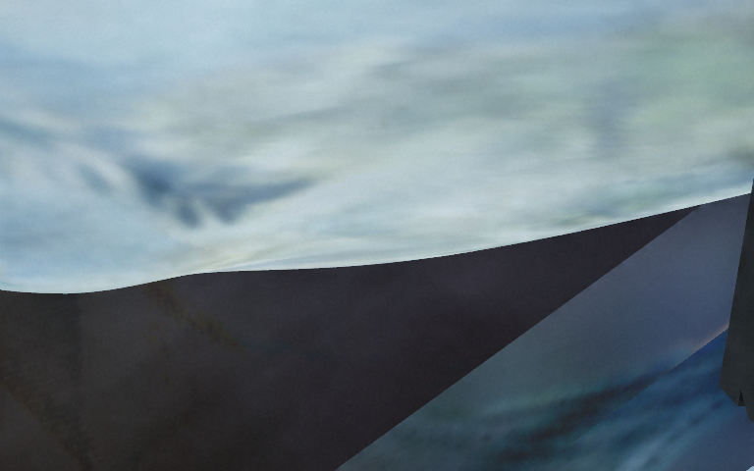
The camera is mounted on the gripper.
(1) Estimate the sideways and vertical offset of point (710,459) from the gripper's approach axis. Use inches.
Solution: 2.2 inches right; 1.6 inches down
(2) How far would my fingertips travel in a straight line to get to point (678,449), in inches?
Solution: 2.8 inches
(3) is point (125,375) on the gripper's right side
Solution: no
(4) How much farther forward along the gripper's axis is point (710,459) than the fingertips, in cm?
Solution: 2.5 centimetres
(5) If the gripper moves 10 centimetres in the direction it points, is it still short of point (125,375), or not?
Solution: no
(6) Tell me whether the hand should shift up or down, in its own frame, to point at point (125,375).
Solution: down
